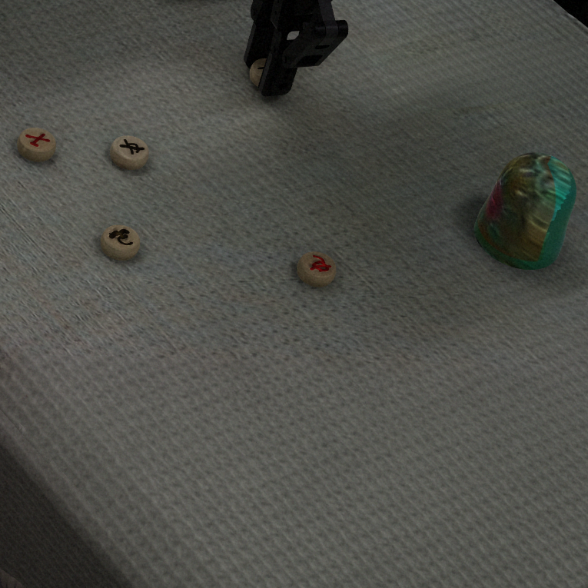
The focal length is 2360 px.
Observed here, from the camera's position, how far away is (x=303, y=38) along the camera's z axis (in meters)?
1.57

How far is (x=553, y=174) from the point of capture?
1559 mm

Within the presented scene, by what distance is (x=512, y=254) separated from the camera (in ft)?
5.18

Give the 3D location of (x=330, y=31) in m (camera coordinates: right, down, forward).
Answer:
(0.024, -0.174, 1.559)

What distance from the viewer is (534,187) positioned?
155.4 centimetres

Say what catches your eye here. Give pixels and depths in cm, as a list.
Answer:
- turquoise brown dome (547, 199): 155.5 cm

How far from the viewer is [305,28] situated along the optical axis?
5.146 ft

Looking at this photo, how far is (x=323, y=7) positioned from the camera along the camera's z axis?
1564 mm

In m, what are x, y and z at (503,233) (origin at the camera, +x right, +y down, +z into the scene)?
(0.140, -0.040, 1.575)

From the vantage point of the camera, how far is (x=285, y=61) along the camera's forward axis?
159.9 cm

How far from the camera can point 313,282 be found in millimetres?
1522

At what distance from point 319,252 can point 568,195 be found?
0.562 ft
